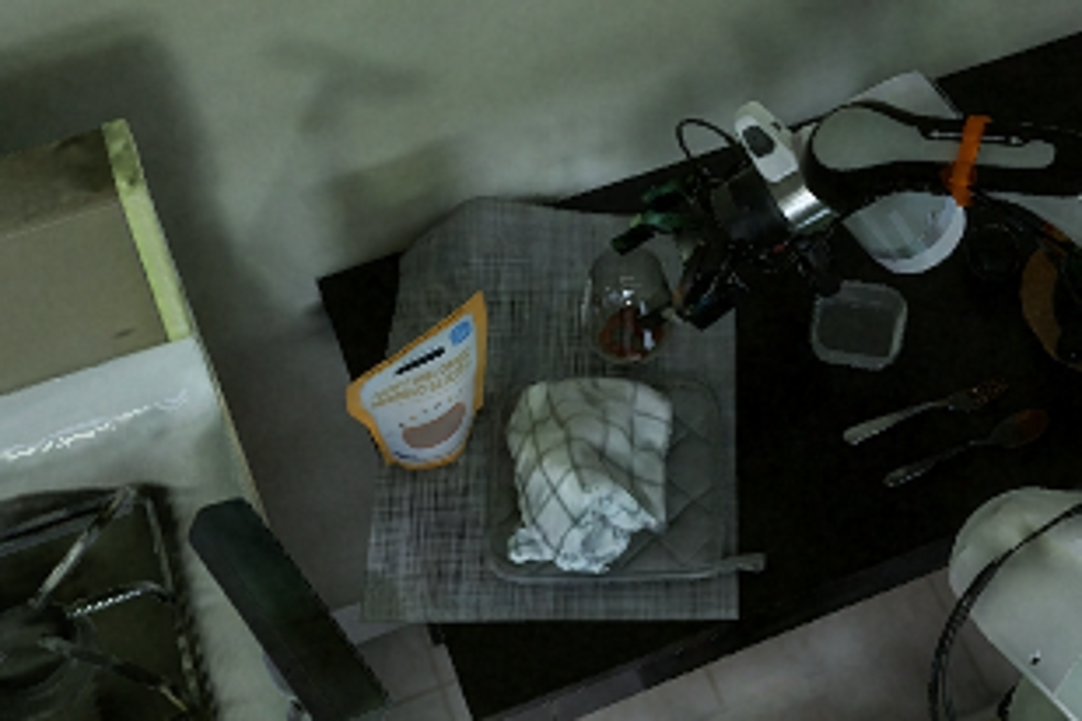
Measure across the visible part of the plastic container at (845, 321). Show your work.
True size ~ 9.2 cm
Edges: (812, 316), (903, 331)
Size in the image = sqrt((903 - 812)**2 + (331 - 316)**2) = 92 px
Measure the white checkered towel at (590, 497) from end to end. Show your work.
True size ~ 18.0 cm
Edges: (590, 378), (590, 570)
Size in the image = 570 - 378 = 192 px
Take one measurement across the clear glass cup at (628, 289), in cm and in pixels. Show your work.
True size ~ 11.1 cm
Edges: (628, 245), (628, 363)
Size in the image = 363 - 245 = 118 px
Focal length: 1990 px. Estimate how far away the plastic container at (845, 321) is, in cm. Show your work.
Depth = focal length * true size / size in the image = 1990 * 9.2 / 92 = 199.0 cm
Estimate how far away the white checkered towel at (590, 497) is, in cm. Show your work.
Depth = focal length * true size / size in the image = 1990 * 18.0 / 192 = 186.6 cm
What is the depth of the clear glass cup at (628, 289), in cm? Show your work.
Depth = focal length * true size / size in the image = 1990 * 11.1 / 118 = 187.2 cm
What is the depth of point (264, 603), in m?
1.131
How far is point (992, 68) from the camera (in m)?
2.168
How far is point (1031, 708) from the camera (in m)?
1.424
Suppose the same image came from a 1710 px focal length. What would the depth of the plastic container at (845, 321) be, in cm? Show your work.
Depth = focal length * true size / size in the image = 1710 * 9.2 / 92 = 171.0 cm
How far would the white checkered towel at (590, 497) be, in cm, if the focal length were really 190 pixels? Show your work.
Depth = focal length * true size / size in the image = 190 * 18.0 / 192 = 17.8 cm
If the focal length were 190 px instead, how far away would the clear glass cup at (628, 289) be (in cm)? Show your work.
Depth = focal length * true size / size in the image = 190 * 11.1 / 118 = 17.9 cm
